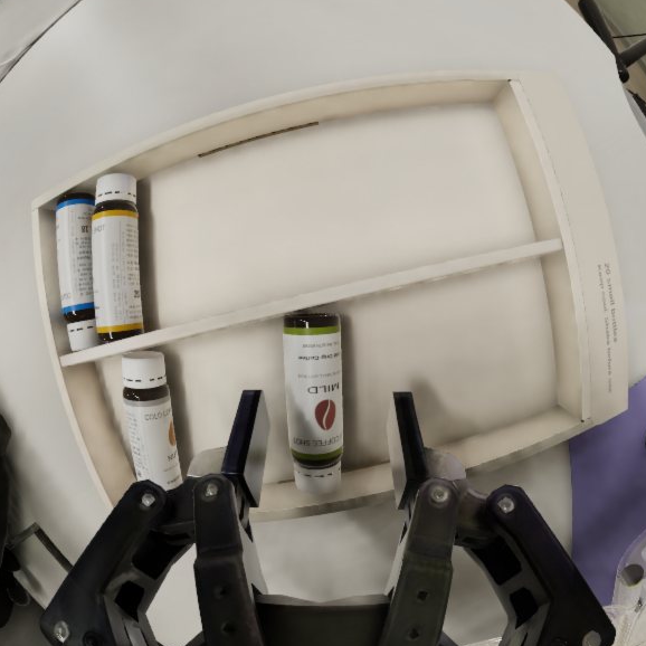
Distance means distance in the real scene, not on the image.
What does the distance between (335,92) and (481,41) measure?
0.373 feet

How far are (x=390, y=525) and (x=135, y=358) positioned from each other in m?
0.16

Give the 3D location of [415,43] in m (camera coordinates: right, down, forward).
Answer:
(0.050, -0.155, 0.138)

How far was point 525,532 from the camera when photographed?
0.211ft

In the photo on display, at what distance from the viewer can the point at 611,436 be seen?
0.15 meters

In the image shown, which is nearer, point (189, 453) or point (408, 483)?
point (408, 483)

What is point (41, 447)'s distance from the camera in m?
0.17

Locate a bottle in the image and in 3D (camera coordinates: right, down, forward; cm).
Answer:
(116, 284), at (-9.2, -1.6, 13.2)

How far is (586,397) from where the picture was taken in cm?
12.5

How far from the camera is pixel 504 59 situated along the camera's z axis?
136 mm

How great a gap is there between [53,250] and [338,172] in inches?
6.07

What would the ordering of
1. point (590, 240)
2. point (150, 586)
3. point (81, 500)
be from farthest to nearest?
point (81, 500), point (590, 240), point (150, 586)

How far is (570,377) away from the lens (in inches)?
5.32

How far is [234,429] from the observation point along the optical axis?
4.03 inches

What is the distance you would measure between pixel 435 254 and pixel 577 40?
8.25 inches

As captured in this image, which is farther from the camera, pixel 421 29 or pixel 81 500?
pixel 81 500

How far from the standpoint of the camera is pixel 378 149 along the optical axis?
0.473 ft

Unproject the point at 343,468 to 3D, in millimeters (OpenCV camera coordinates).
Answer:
(10, 73, 159)
